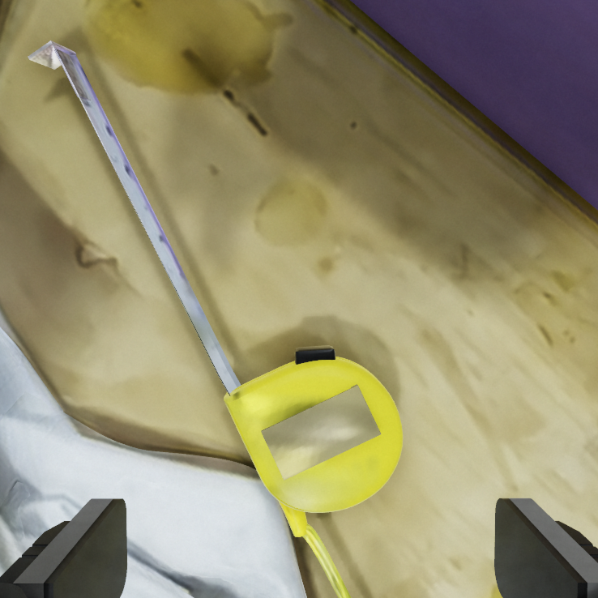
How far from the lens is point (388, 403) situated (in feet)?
0.678

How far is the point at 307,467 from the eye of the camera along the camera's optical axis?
7.98 inches

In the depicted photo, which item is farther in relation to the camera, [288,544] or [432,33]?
[288,544]

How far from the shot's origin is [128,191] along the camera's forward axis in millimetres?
213

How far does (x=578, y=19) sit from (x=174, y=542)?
0.220 meters

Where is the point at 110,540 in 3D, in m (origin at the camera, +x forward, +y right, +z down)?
(0.116, -0.040, 0.051)

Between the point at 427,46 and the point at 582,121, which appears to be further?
the point at 427,46

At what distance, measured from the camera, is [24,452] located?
212mm

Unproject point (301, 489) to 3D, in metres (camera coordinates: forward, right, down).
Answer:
(0.206, 0.001, 0.072)

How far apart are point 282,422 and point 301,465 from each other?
0.057 feet

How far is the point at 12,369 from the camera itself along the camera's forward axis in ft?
0.714

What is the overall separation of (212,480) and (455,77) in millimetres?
187

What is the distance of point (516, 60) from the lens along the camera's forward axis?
0.182m

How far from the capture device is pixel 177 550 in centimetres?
21.2

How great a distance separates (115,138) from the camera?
218 mm

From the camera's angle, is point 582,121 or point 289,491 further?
point 289,491
